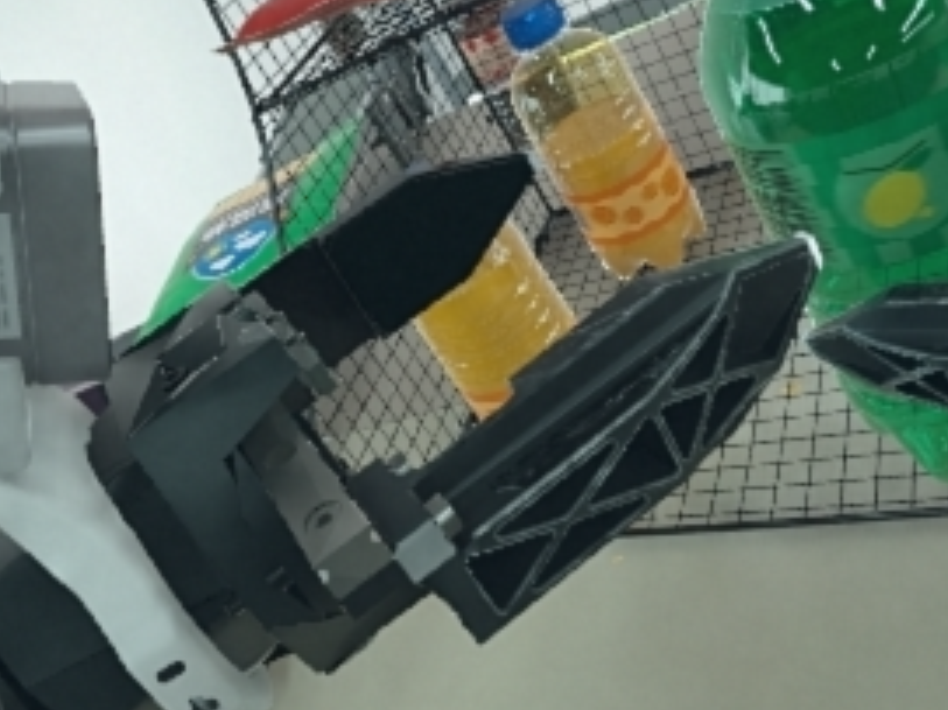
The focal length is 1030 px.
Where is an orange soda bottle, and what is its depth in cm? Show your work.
Pixel: (627, 201)
Edges: (553, 181), (657, 123)
Apparent size = sqrt((657 - 553)^2 + (181 - 123)^2) = 119 px
Physical size ≈ 5.9 cm
Distance = focal length * physical size / apparent size = 1030 * 5.9 / 119 = 51.1 cm
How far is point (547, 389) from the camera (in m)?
0.14
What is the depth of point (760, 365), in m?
0.15
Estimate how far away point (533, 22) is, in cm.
49.9
